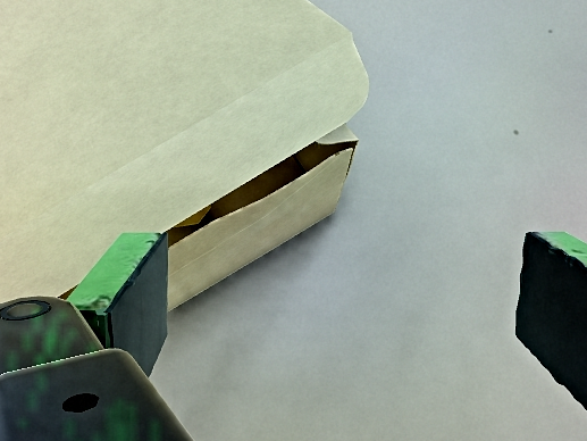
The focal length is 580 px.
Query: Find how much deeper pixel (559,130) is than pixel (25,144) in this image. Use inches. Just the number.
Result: 5.7
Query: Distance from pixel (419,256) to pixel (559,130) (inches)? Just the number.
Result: 4.4
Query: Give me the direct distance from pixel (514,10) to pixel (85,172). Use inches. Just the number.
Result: 11.5
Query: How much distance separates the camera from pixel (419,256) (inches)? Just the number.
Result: 12.1
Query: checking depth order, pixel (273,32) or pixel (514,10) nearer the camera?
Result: pixel (273,32)
